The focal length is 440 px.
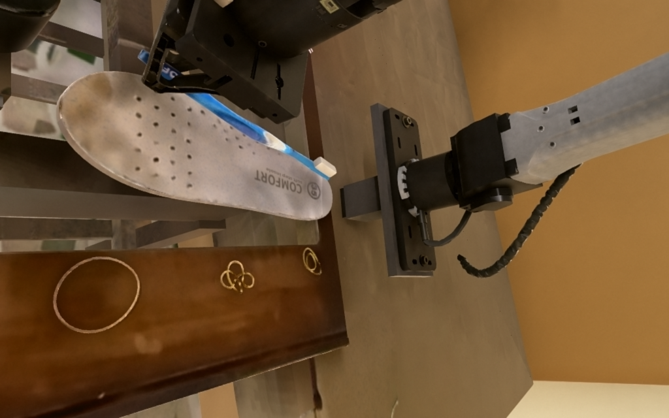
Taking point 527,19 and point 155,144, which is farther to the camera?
point 527,19

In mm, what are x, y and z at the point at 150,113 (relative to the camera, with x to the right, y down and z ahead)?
(-123, -64, 292)

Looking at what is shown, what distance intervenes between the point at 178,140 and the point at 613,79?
0.331 metres

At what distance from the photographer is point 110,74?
10.78 inches

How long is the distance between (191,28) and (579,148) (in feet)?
1.055

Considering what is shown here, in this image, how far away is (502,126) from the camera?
41.4cm

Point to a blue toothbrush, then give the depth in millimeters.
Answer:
(321,163), 355 millimeters

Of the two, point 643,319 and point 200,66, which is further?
point 643,319

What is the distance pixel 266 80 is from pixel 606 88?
28.3 centimetres

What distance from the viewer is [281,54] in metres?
0.208

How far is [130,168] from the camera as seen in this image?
0.903ft

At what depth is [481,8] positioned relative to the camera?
3.395ft

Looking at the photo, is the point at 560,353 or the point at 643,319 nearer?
the point at 643,319

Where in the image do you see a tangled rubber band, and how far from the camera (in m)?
(234, 282), 0.323 m

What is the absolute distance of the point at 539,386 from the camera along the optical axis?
1.313 meters

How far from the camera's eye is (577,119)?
36.2cm

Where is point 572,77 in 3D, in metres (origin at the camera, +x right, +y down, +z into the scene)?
(0.501, -0.277, 0.918)

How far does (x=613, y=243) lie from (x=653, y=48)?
14.98 inches

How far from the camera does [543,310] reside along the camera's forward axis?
0.965 meters
